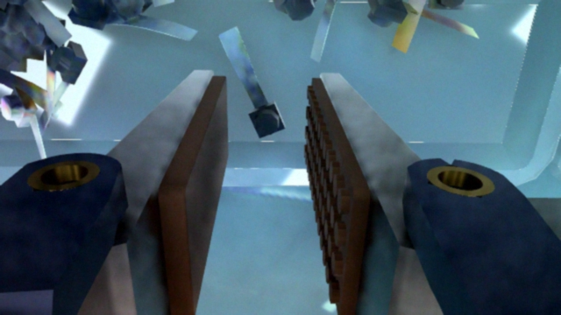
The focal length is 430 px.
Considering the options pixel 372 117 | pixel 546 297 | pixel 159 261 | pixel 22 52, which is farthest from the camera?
pixel 22 52

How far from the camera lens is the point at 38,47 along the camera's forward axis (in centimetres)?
10.6

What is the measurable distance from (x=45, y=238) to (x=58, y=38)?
0.277 ft

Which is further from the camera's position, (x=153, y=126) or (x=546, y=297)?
(x=153, y=126)

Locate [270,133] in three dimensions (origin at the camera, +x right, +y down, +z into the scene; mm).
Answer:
(-3, -6, 111)

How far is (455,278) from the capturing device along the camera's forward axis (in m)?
0.028

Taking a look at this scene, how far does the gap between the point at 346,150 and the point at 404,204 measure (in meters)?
0.019

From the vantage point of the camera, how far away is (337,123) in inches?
2.74

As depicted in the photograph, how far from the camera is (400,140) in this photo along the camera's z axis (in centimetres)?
6.1

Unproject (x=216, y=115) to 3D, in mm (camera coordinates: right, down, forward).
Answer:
(-12, -8, 79)

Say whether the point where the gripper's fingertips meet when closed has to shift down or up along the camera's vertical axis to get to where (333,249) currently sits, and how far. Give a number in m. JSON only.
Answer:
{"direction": "down", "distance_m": 0.021}

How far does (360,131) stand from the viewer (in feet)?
0.211

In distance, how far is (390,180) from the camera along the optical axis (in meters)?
0.050

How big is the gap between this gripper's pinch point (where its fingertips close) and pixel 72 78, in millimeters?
48

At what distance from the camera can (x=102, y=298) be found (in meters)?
0.039

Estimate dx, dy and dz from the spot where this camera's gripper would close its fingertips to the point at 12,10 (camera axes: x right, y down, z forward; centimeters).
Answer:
(-6.0, -2.7, 0.2)

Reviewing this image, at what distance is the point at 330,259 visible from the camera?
65 millimetres

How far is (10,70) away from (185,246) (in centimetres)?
8.7

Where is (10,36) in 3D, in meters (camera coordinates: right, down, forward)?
(-0.066, -0.030, 0.104)

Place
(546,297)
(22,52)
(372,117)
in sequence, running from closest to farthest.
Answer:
(546,297)
(372,117)
(22,52)

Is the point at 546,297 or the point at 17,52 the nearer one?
the point at 546,297

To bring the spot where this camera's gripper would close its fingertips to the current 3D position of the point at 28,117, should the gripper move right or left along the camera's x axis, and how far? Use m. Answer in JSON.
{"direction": "left", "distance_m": 0.062}

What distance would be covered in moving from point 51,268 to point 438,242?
0.027 metres

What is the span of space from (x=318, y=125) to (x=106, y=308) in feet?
0.152

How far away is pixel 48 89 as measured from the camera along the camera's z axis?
110mm

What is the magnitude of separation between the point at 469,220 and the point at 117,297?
31 mm

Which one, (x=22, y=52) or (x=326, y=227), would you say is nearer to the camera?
(x=326, y=227)
